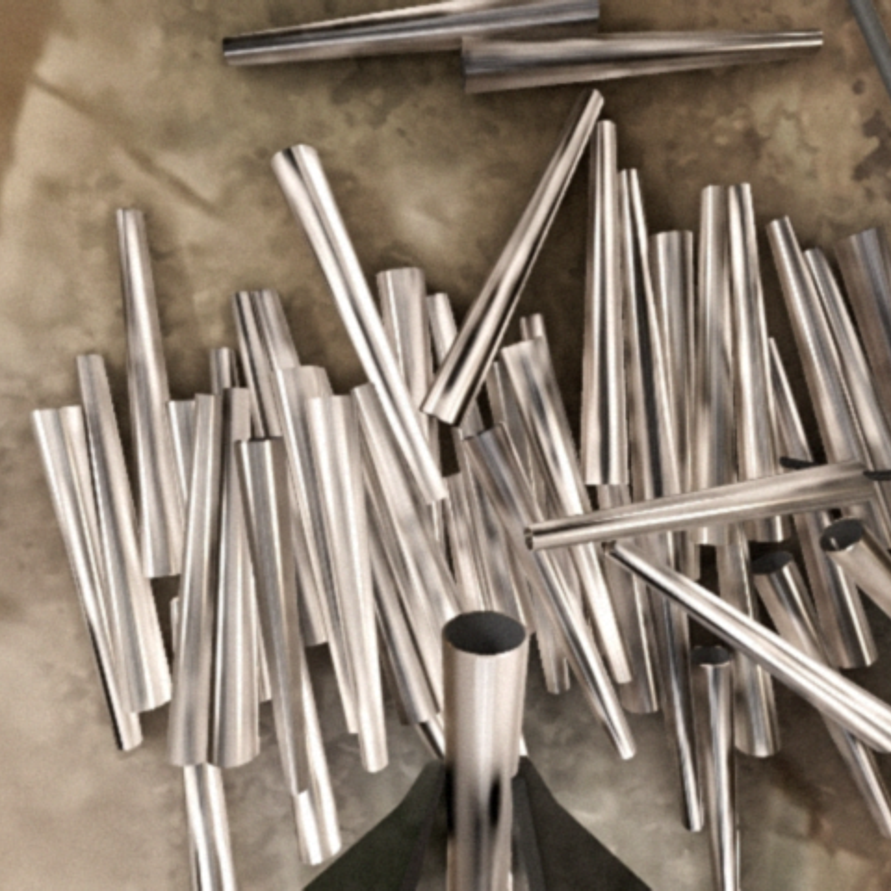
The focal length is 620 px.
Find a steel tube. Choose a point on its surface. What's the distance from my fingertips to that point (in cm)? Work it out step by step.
Where the fingertips would meet: at (481, 808), depth ≈ 16.4 cm
Steel tube: at (520, 54), depth ≈ 25.8 cm
Forward = object depth - fingertip depth = 25.8 - 16.4 = 9.4 cm
Right of the fingertips ≈ 1.5 cm
Down from the fingertips ≈ -25.8 cm
Straight-line distance = sqrt(forward^2 + right^2 + down^2) = sqrt(9.4^2 + 1.5^2 + (-25.8)^2) = 27.5 cm
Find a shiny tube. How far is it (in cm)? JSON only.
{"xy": [867, 247], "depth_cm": 27.2}
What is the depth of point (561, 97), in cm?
27.9
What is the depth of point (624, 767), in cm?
30.9
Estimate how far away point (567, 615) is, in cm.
26.6
